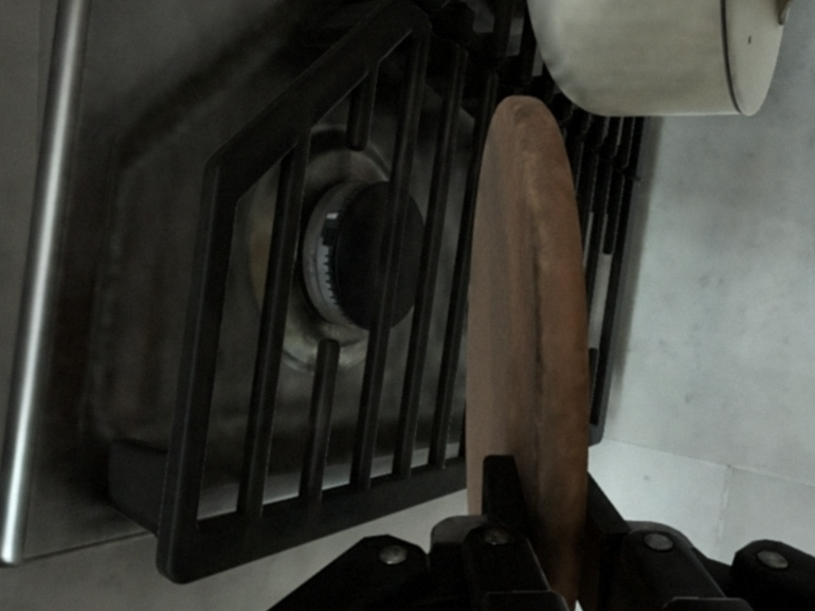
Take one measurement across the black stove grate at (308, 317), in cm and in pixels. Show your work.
Physical size ≈ 24.2 cm
Edges: (275, 553), (354, 4)
Size in the image = √((354 − 275)² + (553 − 4)²) = 555 px
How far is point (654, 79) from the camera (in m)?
0.369
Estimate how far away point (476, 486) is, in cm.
25.3
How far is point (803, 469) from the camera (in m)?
0.593
